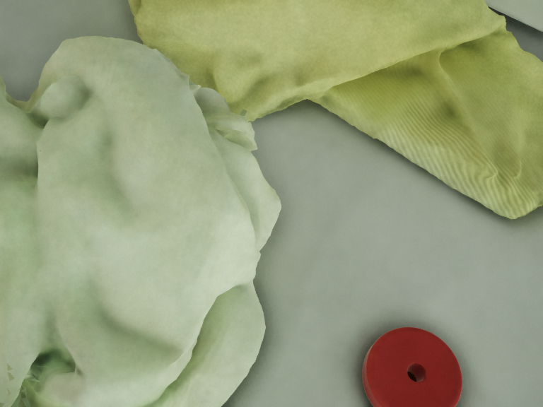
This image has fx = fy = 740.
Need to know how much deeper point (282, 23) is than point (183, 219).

8.3 cm

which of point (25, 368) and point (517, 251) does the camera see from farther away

point (517, 251)

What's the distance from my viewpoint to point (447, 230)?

31.9 cm

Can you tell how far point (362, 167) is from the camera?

32.9 cm

